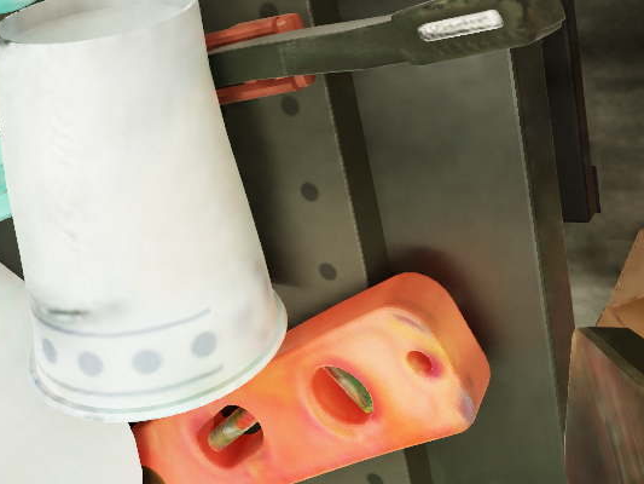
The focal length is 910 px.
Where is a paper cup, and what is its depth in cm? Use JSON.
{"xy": [109, 171], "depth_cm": 20.8}
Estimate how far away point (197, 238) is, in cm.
22.1
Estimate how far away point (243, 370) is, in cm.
23.7
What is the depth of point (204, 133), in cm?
22.1
